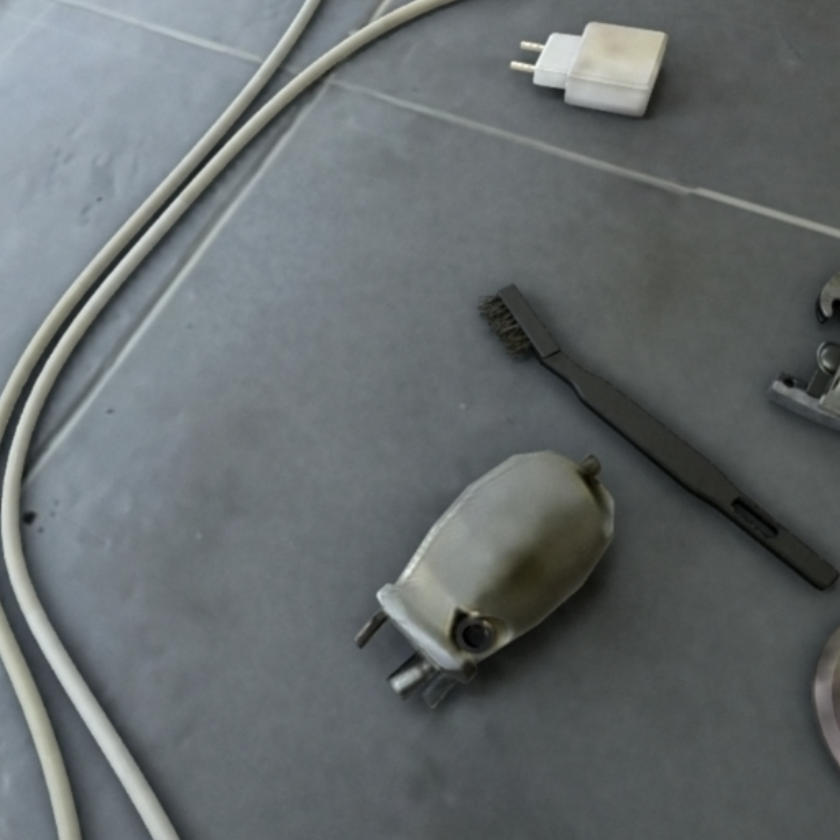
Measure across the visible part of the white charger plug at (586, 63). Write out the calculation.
Real size ≈ 4.8 cm
Edges: (578, 106), (594, 22)
Size in pixels = sqrt((594 - 578)^2 + (106 - 22)^2) = 86 px
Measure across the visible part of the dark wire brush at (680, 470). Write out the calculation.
Real size ≈ 19.4 cm
Edges: (483, 295), (811, 586)
Size in pixels = sqrt((811 - 483)^2 + (586 - 295)^2) = 438 px
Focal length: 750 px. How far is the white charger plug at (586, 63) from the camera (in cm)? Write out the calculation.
Distance = focal length * real size / size in pixels = 750 * 4.8 / 86 = 41.9 cm
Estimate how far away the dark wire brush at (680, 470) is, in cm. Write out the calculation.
Distance = focal length * real size / size in pixels = 750 * 19.4 / 438 = 33.2 cm
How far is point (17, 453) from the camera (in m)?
0.400
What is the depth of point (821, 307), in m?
0.347
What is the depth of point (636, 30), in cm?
42.3
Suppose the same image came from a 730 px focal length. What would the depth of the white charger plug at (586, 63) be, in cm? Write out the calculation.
Distance = focal length * real size / size in pixels = 730 * 4.8 / 86 = 40.7 cm
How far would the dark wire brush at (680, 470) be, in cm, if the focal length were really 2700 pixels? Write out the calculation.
Distance = focal length * real size / size in pixels = 2700 * 19.4 / 438 = 119.6 cm
